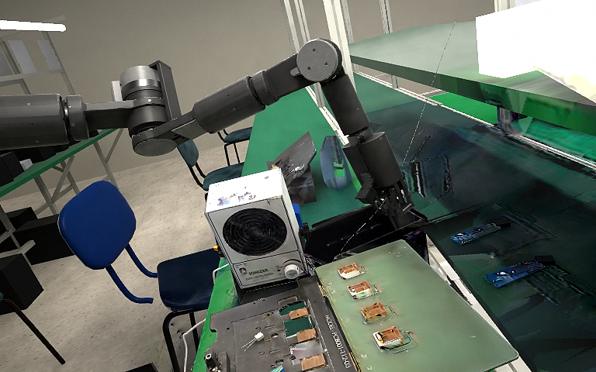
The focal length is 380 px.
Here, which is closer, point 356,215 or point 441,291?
point 441,291

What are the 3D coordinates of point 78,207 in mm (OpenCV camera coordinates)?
(-724, 70, 1259)

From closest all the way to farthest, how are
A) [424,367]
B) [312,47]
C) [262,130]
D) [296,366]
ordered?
[424,367]
[296,366]
[312,47]
[262,130]

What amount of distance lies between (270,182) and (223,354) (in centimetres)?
29.9

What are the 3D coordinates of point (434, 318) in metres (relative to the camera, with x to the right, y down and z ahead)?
(0.153, 0.149, 0.427)

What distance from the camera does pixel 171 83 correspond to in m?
0.678

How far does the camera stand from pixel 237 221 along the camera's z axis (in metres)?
0.673

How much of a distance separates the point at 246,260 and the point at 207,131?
9.97 inches

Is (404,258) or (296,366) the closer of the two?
(296,366)

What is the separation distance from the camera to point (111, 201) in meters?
1.437

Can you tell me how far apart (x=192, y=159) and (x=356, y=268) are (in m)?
2.043

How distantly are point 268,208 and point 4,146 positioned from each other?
413 millimetres

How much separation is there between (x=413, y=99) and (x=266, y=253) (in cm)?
154.9

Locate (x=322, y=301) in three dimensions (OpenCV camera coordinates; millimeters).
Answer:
(35, 163, 538)

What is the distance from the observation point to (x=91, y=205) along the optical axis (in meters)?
1.322

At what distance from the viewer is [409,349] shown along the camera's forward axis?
1.304 feet

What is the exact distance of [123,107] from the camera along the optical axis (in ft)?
2.069

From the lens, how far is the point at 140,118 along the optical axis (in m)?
0.635

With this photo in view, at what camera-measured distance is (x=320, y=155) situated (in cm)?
114.9

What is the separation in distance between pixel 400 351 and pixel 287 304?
19.6 centimetres

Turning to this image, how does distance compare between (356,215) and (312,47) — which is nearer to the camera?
(312,47)

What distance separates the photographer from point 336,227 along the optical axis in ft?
2.380

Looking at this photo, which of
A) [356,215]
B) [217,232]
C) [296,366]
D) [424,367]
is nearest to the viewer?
[424,367]
